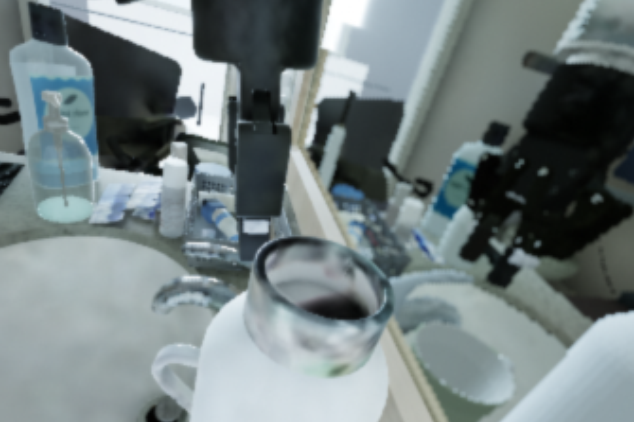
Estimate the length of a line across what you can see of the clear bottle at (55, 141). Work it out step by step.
True span ≈ 17.7 cm
Edges: (47, 90), (69, 223)
Span in pixels = √((69 - 47)² + (223 - 90)²) = 135 px
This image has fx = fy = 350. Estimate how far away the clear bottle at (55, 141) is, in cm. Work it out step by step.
Distance = focal length · true span / span in pixels = 350 · 17.7 / 135 = 45.9 cm
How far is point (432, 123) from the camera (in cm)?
24.8
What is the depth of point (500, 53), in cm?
19.3
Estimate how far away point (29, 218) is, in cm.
50.8
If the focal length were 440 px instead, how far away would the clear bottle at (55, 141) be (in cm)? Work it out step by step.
Distance = focal length · true span / span in pixels = 440 · 17.7 / 135 = 57.7 cm
